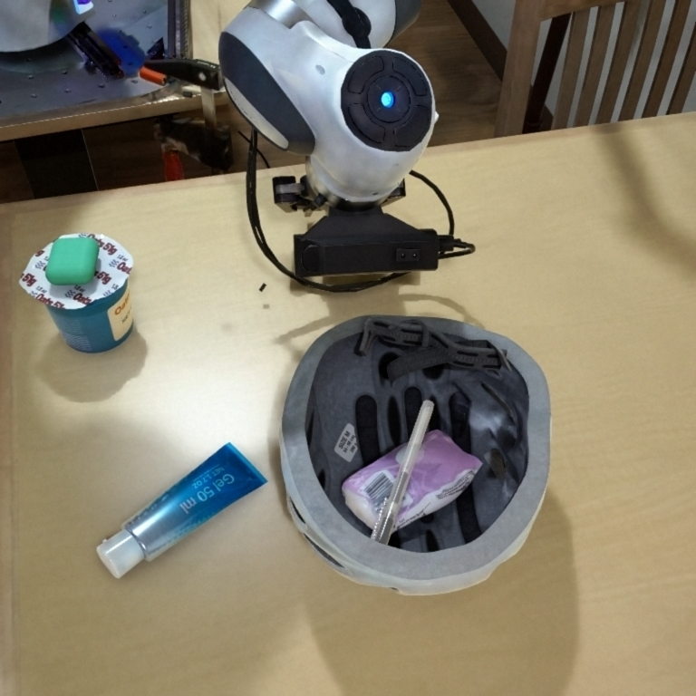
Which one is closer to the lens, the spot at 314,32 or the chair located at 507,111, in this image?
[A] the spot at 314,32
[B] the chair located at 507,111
[A]
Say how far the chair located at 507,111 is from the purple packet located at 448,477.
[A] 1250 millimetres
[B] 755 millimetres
[B]
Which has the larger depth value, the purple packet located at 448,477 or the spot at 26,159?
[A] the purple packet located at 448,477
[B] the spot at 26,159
[B]
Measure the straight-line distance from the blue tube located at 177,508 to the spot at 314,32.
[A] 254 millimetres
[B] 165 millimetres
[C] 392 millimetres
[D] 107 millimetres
[C]
